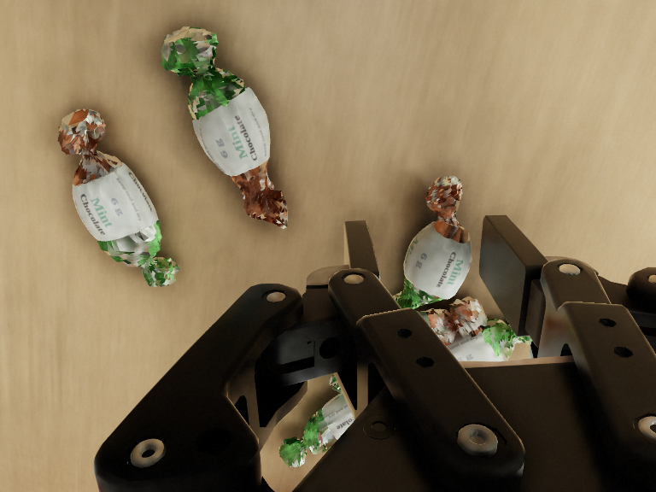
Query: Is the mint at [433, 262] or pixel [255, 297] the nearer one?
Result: Pixel [255, 297], I think.
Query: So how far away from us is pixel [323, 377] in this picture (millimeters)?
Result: I'd say 208 mm.
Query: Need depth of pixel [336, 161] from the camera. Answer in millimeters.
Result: 174 mm or so.
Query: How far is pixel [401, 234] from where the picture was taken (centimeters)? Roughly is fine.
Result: I'd estimate 18 cm.
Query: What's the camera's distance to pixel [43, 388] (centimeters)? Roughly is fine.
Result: 21 cm.
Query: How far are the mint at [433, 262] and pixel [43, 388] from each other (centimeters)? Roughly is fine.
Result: ~15 cm
